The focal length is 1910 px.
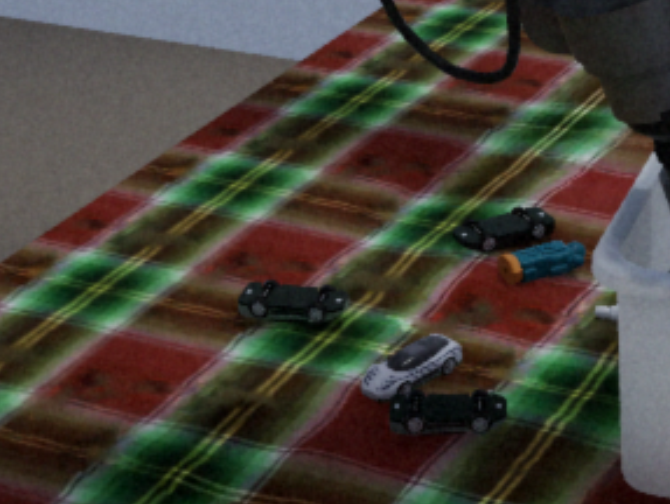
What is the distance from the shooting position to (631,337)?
911mm

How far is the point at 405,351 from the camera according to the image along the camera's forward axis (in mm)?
1053

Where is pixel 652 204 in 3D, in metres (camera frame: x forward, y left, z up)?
(0.967, -0.161, 0.024)

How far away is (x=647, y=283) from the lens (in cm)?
88.0

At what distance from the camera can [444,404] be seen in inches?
39.68

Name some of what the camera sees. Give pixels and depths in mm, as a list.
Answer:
- black toy car [535,220]: 1187 mm
- white toy race car [442,360]: 1057 mm
- teal toy [519,267]: 1143 mm

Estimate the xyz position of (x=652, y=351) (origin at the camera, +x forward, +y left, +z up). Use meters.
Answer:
(0.907, -0.151, -0.047)

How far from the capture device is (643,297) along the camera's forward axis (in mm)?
896

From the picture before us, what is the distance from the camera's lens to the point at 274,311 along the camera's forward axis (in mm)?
1115

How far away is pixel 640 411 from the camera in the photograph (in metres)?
0.927

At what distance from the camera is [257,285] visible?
113.5 centimetres

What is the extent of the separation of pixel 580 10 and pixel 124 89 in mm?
2011
